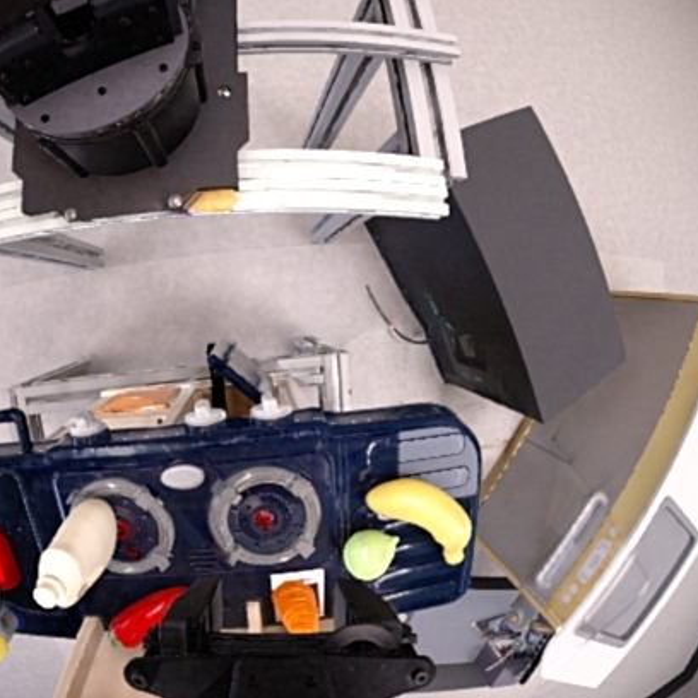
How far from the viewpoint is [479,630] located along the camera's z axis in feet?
3.30

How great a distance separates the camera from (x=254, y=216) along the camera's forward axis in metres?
0.77

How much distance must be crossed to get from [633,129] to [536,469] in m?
1.03

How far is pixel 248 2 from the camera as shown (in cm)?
71.0

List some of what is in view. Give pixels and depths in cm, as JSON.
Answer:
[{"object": "grey faucet", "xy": [4, 627], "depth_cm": 21.5}, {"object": "yellow banana", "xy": [455, 534], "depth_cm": 28.8}, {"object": "white bottle", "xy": [84, 565], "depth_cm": 18.7}, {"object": "orange carrot", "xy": [301, 606], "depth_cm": 27.3}]

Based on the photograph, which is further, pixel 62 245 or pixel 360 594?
pixel 62 245

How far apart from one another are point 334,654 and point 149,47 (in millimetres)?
256

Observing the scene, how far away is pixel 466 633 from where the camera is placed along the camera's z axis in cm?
99.5

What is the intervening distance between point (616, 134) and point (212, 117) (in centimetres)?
122.7

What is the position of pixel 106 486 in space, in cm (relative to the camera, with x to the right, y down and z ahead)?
(-16.6, 9.4, 25.0)

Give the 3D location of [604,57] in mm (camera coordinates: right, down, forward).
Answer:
(812, -887, 943)

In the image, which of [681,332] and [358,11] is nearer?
[358,11]

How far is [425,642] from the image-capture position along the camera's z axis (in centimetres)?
96.3

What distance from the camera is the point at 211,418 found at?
0.27 meters

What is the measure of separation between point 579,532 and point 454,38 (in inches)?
29.31

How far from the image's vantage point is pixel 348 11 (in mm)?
763

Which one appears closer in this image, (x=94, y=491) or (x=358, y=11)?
(x=94, y=491)

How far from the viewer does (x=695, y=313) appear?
2.095 feet
